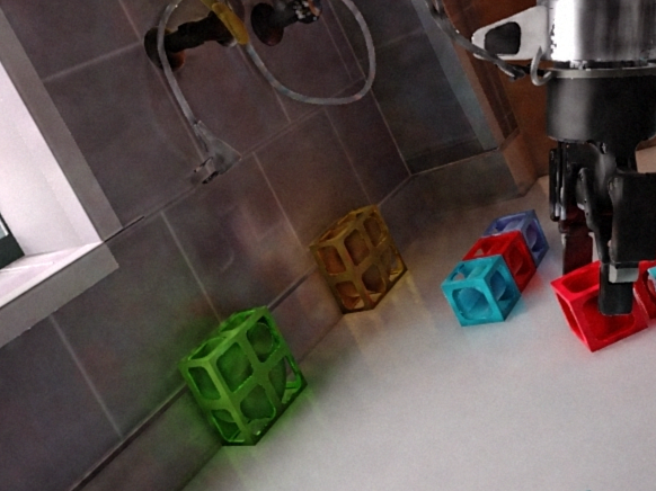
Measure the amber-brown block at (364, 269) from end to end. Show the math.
Real size ~ 11.0 cm
Edges: (339, 219), (380, 301)
Apparent size = sqrt((380 - 339)**2 + (301 - 219)**2) = 92 px
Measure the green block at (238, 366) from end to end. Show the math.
Real size ~ 10.3 cm
Edges: (217, 327), (271, 425)
Apparent size = sqrt((271 - 217)**2 + (425 - 327)**2) = 112 px
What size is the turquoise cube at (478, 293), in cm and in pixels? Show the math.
Real size ~ 6.2 cm
Edges: (451, 307), (511, 277)
Apparent size = sqrt((511 - 451)**2 + (307 - 277)**2) = 67 px
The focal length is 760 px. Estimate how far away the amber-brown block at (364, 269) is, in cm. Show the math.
Distance from the camera = focal length * real size / apparent size = 760 * 11.0 / 92 = 90.9 cm
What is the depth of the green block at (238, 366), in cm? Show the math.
Distance from the camera = focal length * real size / apparent size = 760 * 10.3 / 112 = 69.9 cm
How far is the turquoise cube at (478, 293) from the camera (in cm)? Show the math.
Distance from the camera = focal length * real size / apparent size = 760 * 6.2 / 67 = 70.3 cm
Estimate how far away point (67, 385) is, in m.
0.63
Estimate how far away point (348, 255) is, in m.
0.83
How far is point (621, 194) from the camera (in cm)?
48.3
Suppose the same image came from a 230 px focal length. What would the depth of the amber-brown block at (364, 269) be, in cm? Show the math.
Distance from the camera = focal length * real size / apparent size = 230 * 11.0 / 92 = 27.5 cm
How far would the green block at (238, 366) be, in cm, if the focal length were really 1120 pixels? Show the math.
Distance from the camera = focal length * real size / apparent size = 1120 * 10.3 / 112 = 103.0 cm
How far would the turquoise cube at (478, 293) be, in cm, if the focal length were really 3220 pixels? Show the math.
Distance from the camera = focal length * real size / apparent size = 3220 * 6.2 / 67 = 298.0 cm
